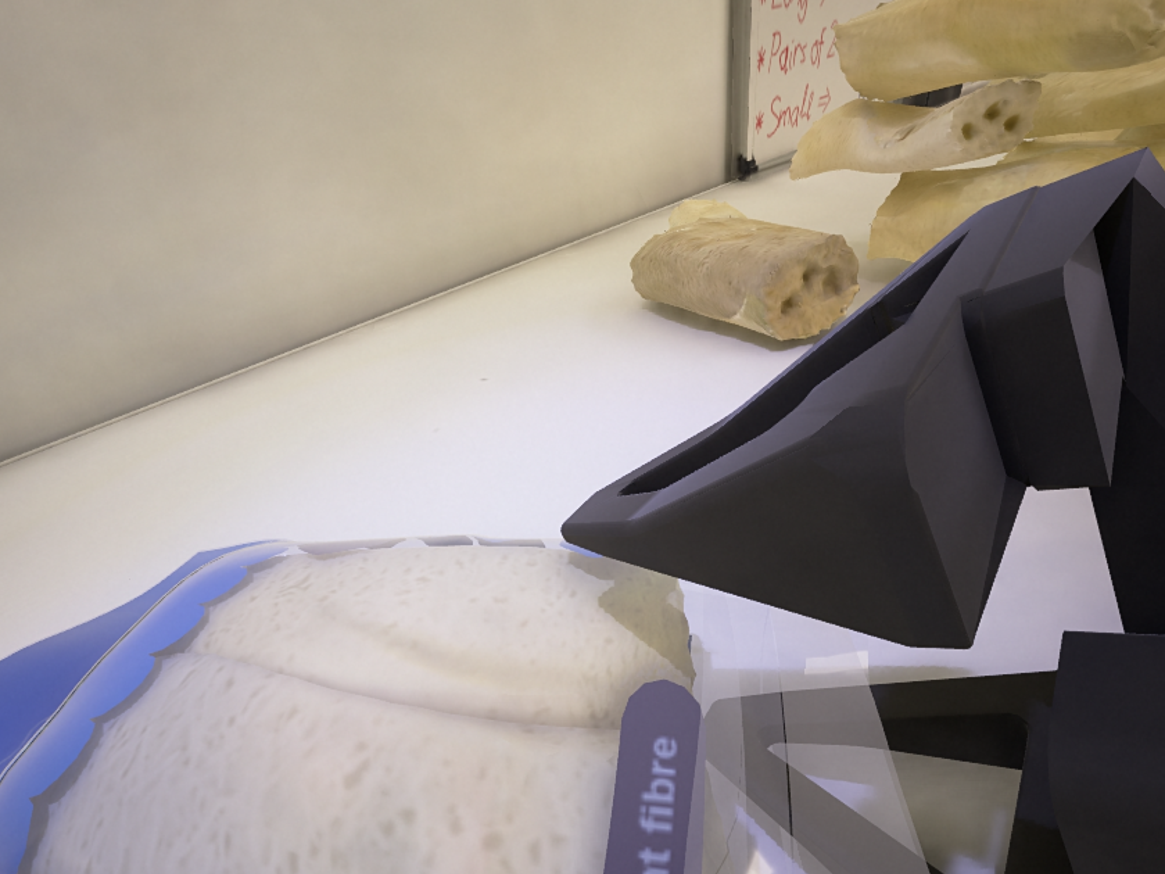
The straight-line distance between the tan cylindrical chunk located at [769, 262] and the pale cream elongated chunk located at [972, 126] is 123 mm.
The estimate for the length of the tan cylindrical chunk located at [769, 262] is 153 mm.
